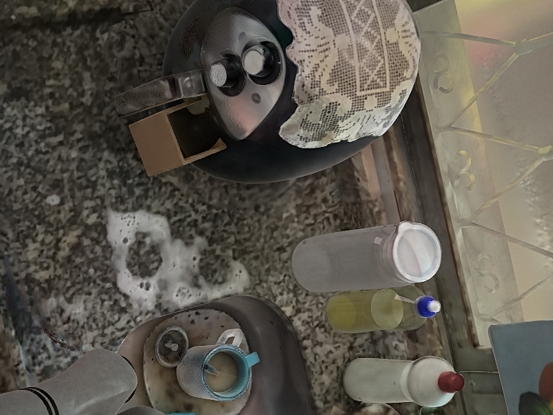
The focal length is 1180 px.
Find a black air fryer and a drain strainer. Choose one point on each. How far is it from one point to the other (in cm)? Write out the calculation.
Black air fryer: at (231, 107), depth ≈ 152.3 cm
Drain strainer: at (169, 356), depth ≈ 182.0 cm
Difference across the image ≈ 37.2 cm
Depth difference = 182.0 − 152.3 = 29.7 cm
Distance = √(difference across the image² + depth difference²) = √(37.2² + 29.7²) = 47.6 cm
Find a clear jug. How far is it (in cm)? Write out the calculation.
Pixel: (358, 259)
Opposite edges: (346, 230), (354, 290)
Span in pixels = √((354 − 346)² + (290 − 230)²) = 61 px
Actual span ≈ 8.6 cm
Distance = focal length × actual span ÷ span in pixels = 1180 × 8.6 ÷ 61 = 166.4 cm
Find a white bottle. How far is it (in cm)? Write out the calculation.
Pixel: (384, 377)
Opposite edges: (399, 360), (399, 402)
Span in pixels = 402 − 360 = 42 px
Actual span ≈ 6.1 cm
Distance = focal length × actual span ÷ span in pixels = 1180 × 6.1 ÷ 42 = 171.4 cm
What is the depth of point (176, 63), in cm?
160.7
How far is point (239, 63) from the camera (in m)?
1.490
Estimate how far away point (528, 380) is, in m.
1.566
